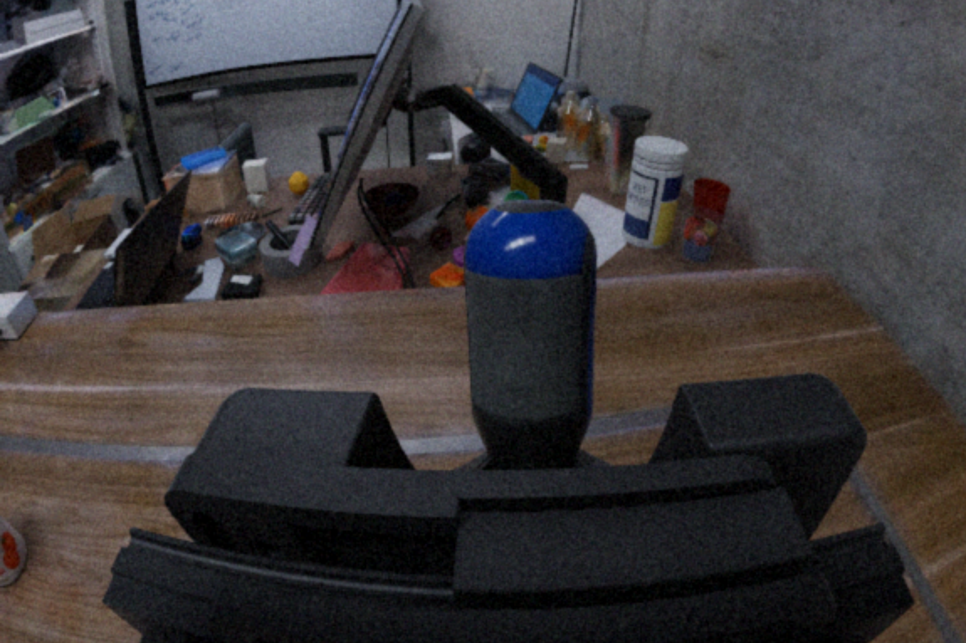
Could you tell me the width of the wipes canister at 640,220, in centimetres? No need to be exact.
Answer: Just about 10 centimetres.
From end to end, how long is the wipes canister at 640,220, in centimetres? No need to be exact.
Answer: Estimated 23 centimetres.
